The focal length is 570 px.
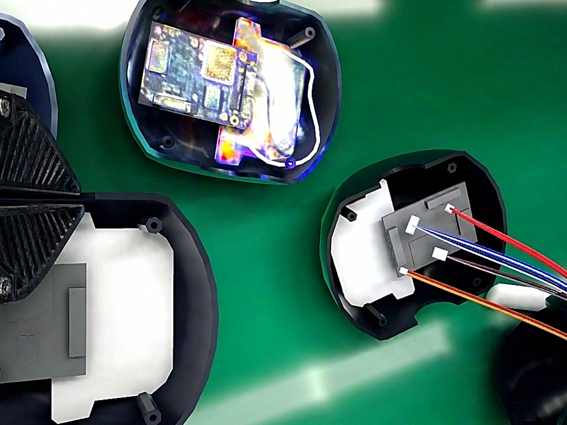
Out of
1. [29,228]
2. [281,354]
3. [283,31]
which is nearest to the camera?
[29,228]

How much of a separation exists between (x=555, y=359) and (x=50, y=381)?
1.074ft

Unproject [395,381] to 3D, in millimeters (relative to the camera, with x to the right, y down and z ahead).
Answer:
(72, 109, 369)

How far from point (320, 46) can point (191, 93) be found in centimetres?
7.4

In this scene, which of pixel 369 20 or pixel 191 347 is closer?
pixel 191 347

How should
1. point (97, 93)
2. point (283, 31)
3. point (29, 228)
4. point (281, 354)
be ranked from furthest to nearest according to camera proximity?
point (281, 354) > point (283, 31) > point (97, 93) > point (29, 228)

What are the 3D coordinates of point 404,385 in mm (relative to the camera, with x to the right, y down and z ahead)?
(79, 113, 372)

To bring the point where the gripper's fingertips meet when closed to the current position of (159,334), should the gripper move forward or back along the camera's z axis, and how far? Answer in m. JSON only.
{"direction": "forward", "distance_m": 0.027}

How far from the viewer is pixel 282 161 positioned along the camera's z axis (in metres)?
0.28

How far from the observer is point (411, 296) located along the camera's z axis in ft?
1.15

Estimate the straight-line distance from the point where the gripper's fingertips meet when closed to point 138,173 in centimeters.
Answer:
10.6

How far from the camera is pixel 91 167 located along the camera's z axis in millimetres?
285

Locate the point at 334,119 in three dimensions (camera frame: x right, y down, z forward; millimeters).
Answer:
(26, -48, 293)

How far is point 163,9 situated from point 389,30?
0.15 metres

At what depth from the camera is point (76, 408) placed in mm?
206

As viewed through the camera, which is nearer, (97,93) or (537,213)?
(97,93)

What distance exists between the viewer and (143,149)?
0.26 meters

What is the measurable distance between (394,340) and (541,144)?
7.40 inches

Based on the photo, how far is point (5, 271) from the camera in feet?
0.47

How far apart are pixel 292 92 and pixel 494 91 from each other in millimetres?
175

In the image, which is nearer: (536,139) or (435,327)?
(435,327)

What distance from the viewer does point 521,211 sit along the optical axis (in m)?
0.42

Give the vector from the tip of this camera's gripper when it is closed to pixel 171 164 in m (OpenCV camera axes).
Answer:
(0.027, -0.018, 0.079)

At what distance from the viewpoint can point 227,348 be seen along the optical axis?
318 millimetres

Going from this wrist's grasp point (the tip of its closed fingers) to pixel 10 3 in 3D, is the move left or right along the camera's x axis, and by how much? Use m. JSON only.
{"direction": "left", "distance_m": 0.048}

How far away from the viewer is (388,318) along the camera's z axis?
33.6cm
